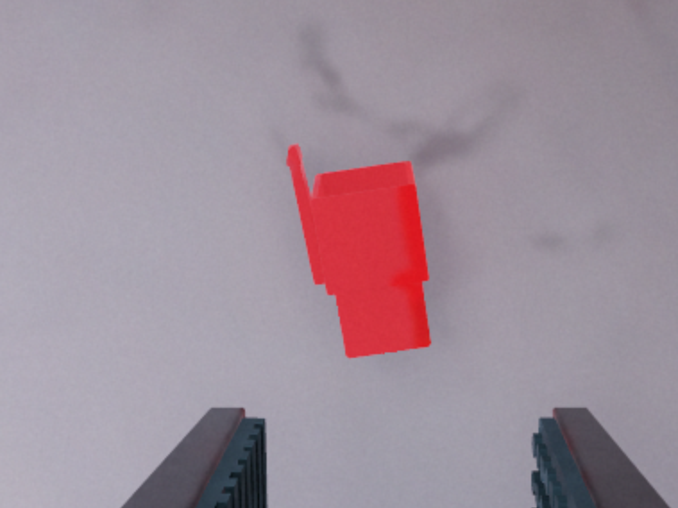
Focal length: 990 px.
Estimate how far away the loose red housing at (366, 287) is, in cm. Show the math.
Real span ≈ 3.2 cm
Edge pixels: (350, 170), (376, 353)
Span in pixels = √((376 - 350)² + (353 - 170)²) = 185 px
Distance = focal length · real span / span in pixels = 990 · 3.2 / 185 = 17.1 cm
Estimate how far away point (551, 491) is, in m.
0.114
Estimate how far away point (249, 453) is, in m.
0.119
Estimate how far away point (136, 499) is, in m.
0.103
